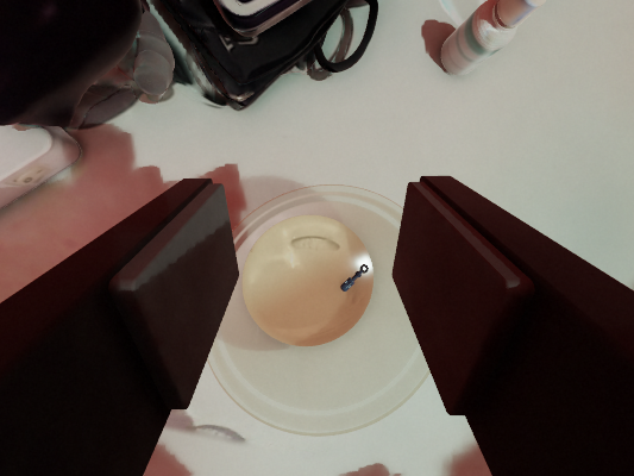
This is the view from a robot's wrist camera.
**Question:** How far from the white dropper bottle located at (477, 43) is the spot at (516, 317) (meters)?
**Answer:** 0.216

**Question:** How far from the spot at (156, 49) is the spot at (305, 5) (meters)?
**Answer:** 0.091

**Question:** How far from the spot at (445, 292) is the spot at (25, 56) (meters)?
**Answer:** 0.150

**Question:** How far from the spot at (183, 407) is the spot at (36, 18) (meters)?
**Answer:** 0.128

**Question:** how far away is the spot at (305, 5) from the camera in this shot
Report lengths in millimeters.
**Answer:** 163

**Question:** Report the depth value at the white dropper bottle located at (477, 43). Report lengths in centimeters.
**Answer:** 18.0

